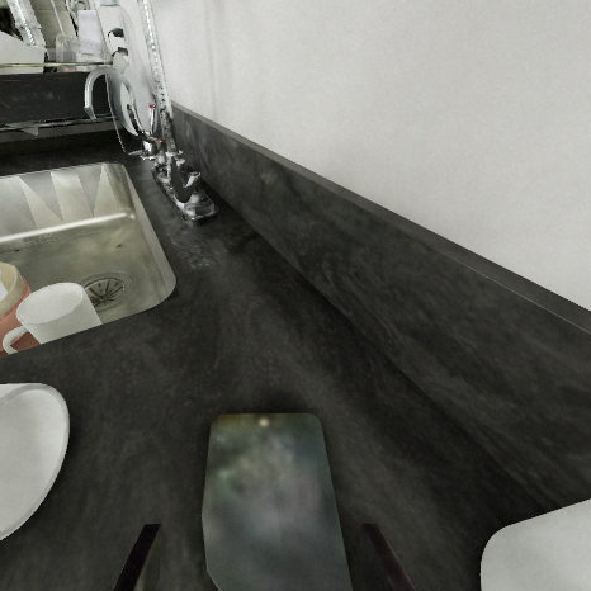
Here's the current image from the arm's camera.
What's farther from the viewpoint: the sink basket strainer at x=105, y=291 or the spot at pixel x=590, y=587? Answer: The sink basket strainer at x=105, y=291.
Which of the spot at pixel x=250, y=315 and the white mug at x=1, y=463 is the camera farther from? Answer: The spot at pixel x=250, y=315.
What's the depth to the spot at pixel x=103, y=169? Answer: 55.2cm.
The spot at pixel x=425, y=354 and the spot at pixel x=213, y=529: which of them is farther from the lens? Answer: The spot at pixel x=425, y=354.
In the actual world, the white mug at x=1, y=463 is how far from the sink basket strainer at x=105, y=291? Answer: 41.5cm.
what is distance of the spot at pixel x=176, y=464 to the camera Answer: 15.8cm.
